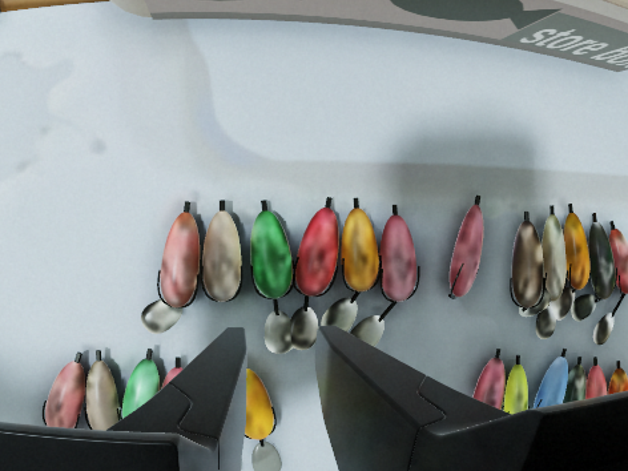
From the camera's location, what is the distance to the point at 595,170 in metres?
0.223

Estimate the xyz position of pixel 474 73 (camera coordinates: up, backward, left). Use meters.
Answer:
(0.072, -0.209, -0.074)

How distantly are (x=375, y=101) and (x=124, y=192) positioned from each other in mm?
108

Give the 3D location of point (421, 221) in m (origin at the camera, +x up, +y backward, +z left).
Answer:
(0.006, -0.205, -0.045)

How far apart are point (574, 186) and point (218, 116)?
17.0 centimetres

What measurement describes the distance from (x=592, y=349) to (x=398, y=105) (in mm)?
158

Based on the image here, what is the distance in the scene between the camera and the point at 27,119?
0.174m

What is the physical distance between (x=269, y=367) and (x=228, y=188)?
0.243 ft

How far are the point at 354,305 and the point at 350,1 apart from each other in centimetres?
11.7

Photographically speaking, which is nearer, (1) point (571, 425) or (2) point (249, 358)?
(1) point (571, 425)

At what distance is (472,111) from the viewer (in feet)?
0.685

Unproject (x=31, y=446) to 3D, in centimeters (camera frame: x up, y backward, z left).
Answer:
(-1.7, -3.2, 2.2)

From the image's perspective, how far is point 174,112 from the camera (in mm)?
185

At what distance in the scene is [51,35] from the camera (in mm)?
174

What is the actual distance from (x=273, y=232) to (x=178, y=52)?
0.082m

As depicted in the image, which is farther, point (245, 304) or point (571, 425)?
point (245, 304)

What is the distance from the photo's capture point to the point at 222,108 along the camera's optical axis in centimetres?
18.9

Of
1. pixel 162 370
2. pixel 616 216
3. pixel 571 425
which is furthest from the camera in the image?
pixel 616 216

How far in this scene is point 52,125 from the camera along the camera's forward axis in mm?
176

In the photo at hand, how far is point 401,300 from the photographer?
0.196 metres

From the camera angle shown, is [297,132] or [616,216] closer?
[297,132]

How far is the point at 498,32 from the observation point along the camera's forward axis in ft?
0.617

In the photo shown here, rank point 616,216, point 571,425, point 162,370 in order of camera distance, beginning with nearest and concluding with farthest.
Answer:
1. point 571,425
2. point 162,370
3. point 616,216
